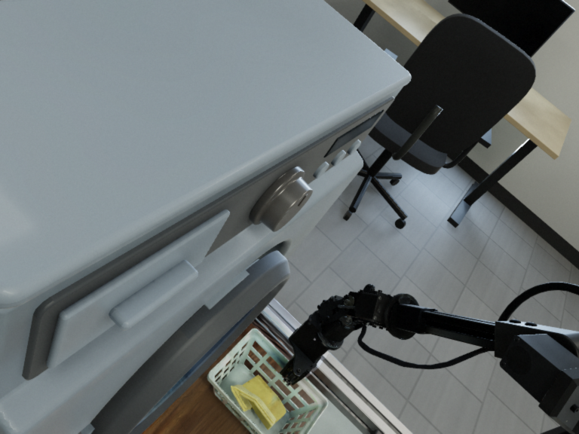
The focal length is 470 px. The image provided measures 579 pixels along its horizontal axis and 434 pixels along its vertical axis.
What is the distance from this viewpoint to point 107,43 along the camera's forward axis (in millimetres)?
245

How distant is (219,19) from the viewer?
31.8 cm

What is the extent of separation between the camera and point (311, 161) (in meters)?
0.338

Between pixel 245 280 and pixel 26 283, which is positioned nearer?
pixel 26 283

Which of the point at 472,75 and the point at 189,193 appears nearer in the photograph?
the point at 189,193

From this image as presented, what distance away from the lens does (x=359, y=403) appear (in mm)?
709

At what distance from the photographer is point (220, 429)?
0.628 metres

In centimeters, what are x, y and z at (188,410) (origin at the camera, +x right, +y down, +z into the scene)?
(-13.5, 25.8, 62.4)

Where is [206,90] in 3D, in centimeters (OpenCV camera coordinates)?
(-4.6, -7.0, 25.9)

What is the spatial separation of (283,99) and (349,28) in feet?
0.560

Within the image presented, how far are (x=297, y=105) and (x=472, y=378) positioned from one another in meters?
2.203

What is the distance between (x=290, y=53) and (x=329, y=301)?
351 mm

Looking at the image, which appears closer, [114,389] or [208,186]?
[208,186]

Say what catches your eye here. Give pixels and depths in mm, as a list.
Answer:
- yellow cloth [275, 411]: 648 mm
- white basket [239, 370]: 678 mm
- washing machine dial [273, 212]: 297 mm
- washing machine soap drawer [124, 293]: 208 mm

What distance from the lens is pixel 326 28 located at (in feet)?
1.295

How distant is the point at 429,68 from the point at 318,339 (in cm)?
163.6

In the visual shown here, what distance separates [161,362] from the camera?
32.5 centimetres

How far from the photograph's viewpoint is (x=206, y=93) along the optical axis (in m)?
0.257
